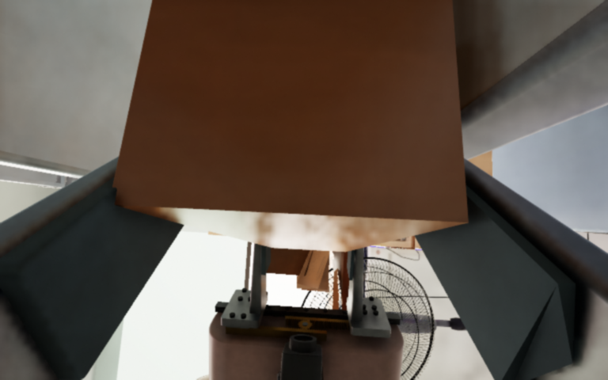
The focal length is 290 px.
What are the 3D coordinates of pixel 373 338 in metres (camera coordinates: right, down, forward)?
(0.050, 0.106, 0.207)

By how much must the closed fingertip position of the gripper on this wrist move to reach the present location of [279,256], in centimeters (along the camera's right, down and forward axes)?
(-2.1, 6.3, 19.8)

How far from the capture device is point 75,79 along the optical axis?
0.369 meters

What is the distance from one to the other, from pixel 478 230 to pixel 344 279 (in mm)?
249

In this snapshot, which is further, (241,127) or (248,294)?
(248,294)

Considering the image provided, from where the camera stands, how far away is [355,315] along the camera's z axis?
0.203 meters

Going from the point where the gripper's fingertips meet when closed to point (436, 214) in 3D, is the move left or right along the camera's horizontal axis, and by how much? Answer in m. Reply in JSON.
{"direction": "right", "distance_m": 0.022}

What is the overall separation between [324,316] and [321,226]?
189 millimetres

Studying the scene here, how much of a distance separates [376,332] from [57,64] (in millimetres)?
445

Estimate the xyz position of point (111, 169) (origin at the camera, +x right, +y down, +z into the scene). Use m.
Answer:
(-0.035, -0.004, 0.053)

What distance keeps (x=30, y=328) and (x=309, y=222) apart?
1.63 inches

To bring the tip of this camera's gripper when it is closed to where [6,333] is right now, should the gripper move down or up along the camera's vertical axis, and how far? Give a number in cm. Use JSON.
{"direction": "down", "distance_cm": 1.8}

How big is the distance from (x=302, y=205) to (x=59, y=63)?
0.446 meters

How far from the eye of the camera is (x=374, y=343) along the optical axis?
0.664ft

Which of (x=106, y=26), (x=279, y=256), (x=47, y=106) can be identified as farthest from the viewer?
(x=106, y=26)

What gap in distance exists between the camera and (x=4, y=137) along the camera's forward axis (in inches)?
11.41

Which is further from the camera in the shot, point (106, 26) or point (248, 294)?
point (106, 26)

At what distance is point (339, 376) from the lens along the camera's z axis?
200 mm

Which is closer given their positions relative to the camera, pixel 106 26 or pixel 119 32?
pixel 106 26

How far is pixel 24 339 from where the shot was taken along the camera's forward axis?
0.036m

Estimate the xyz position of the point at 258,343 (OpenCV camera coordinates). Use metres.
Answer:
(-0.032, 0.106, 0.200)

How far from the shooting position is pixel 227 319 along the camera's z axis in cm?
20.1

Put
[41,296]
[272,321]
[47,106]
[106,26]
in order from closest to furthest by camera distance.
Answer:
[41,296] < [272,321] < [47,106] < [106,26]

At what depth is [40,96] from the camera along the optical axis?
325 mm

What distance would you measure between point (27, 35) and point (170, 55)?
15.54 inches

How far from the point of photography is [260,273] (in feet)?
0.661

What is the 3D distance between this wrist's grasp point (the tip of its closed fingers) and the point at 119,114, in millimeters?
488
